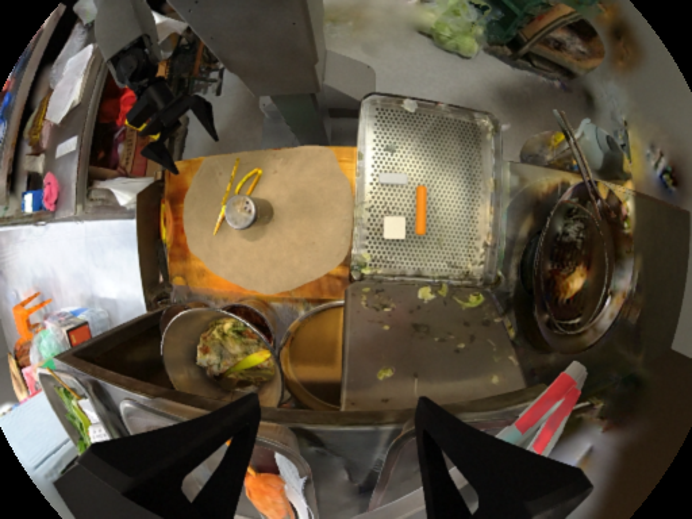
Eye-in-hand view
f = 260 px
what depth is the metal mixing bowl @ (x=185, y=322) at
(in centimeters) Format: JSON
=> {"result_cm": 47}
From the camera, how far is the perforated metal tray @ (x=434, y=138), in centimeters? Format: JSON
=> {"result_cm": 49}
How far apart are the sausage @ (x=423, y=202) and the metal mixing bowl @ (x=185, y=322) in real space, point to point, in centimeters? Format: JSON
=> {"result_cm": 54}
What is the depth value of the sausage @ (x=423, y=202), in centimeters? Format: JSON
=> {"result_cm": 49}
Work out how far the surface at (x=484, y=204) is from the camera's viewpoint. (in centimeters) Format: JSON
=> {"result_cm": 50}
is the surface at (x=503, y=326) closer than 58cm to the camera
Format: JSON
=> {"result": true}
